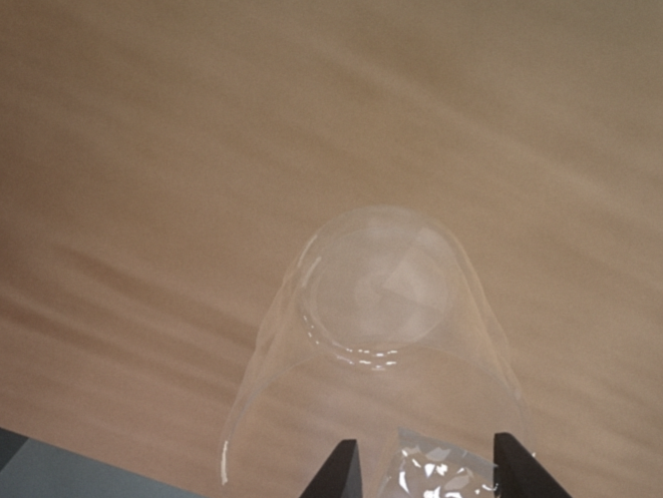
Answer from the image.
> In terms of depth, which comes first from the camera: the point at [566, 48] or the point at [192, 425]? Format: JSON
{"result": "point at [566, 48]"}
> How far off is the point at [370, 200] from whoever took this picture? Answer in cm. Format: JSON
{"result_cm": 18.4}
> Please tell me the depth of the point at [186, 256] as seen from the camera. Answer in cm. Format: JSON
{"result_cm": 19.9}
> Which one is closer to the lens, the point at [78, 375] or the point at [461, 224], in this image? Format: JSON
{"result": "point at [461, 224]"}
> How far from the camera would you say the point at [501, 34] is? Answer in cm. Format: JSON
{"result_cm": 15.9}
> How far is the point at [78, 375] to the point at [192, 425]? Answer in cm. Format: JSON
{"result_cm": 4.7}
